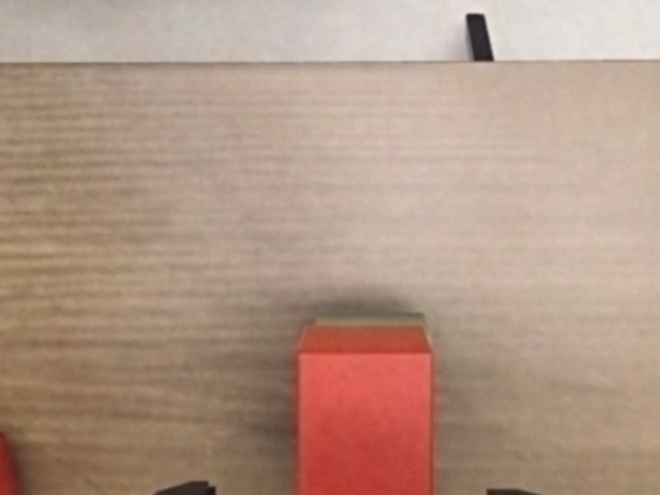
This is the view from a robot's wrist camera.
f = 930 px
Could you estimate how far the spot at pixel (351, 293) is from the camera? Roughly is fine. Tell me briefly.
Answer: It's about 27 cm away.
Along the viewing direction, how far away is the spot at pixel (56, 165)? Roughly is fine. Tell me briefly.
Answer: Somewhere near 26 cm.
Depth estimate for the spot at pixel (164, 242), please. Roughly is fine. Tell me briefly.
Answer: Looks like 27 cm.
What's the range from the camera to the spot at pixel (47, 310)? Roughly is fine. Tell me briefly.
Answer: It's about 27 cm away.
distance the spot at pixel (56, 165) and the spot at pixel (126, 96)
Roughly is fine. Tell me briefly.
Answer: That's roughly 3 cm.
